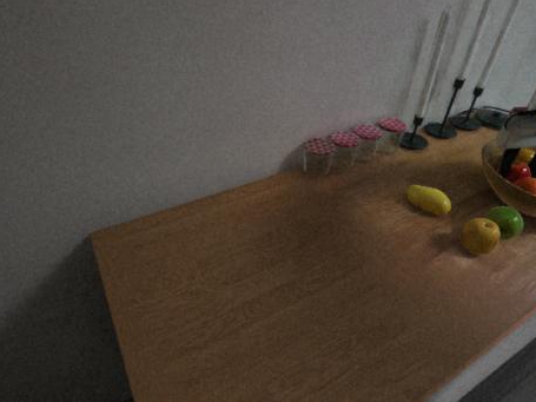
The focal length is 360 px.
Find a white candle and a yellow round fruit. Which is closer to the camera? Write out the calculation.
White candle: at (432, 73), depth ≈ 110.4 cm
Yellow round fruit: at (481, 236), depth ≈ 80.2 cm
Depths: 80.2 < 110.4
Closer to the camera: yellow round fruit
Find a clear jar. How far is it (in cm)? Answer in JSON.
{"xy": [341, 157], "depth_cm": 107.6}
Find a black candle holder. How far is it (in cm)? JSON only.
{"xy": [412, 144], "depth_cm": 123.3}
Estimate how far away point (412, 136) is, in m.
1.243
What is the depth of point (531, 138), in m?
0.893
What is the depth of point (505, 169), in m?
0.955
